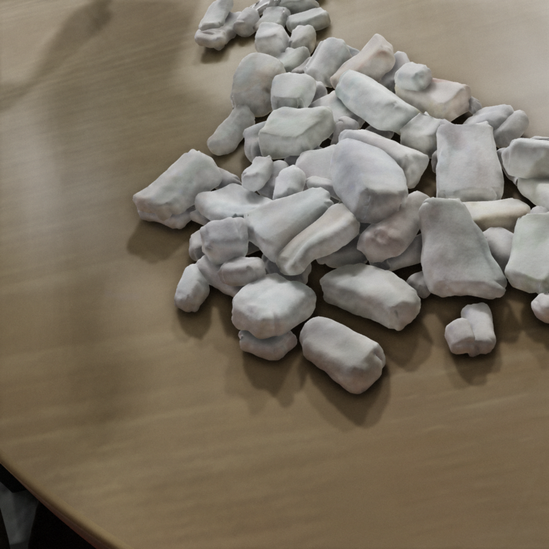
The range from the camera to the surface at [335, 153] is 25.7 cm.
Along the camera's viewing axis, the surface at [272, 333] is 22.8 cm out.
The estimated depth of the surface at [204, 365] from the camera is 23.9 cm.
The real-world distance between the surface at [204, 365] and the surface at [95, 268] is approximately 6.9 cm.
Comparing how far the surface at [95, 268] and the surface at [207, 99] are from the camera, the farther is the surface at [207, 99].
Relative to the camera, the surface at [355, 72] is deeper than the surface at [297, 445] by 8.7 cm.
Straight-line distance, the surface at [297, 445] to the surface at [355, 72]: 15.6 cm.
